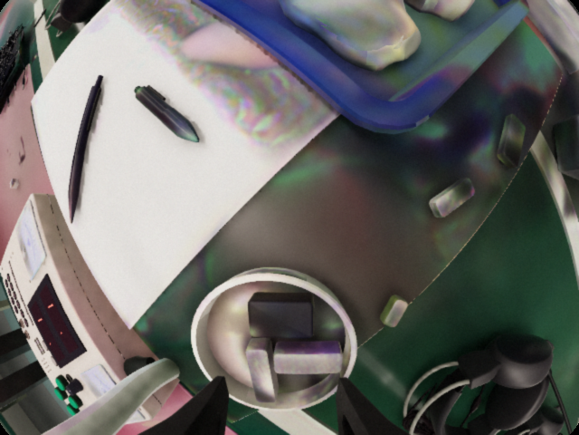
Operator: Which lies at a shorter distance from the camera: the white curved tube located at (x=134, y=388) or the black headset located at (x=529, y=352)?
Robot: the white curved tube
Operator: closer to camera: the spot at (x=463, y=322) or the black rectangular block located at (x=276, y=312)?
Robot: the black rectangular block located at (x=276, y=312)
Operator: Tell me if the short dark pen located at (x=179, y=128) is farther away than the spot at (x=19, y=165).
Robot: no
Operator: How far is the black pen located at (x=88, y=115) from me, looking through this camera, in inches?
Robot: 5.3 inches
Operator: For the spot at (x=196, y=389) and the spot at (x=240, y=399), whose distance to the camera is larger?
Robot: the spot at (x=196, y=389)
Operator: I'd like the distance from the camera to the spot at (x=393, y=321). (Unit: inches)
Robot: 4.8 inches
